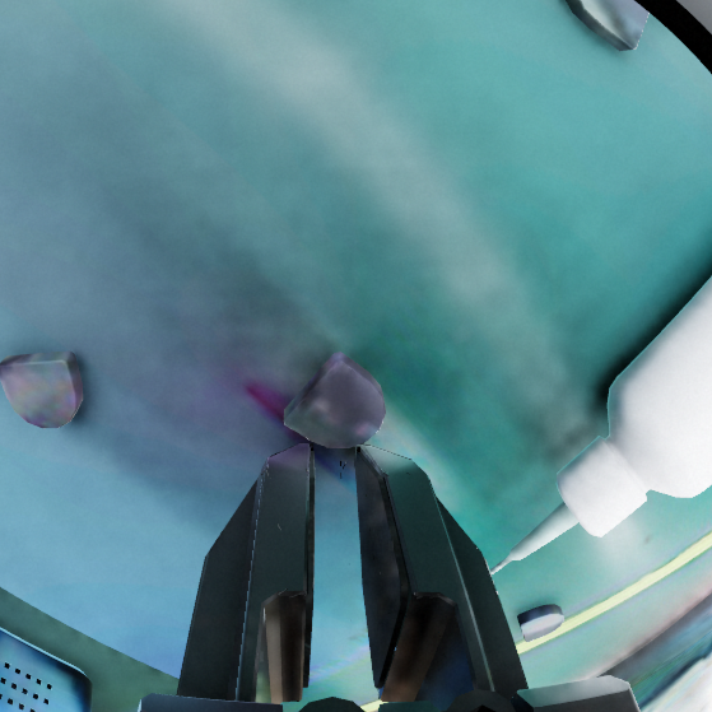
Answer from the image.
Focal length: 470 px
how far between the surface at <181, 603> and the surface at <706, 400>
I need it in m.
about 0.153m

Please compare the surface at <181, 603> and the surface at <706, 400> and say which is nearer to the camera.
the surface at <706, 400>

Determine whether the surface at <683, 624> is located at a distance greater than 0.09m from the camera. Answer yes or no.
yes

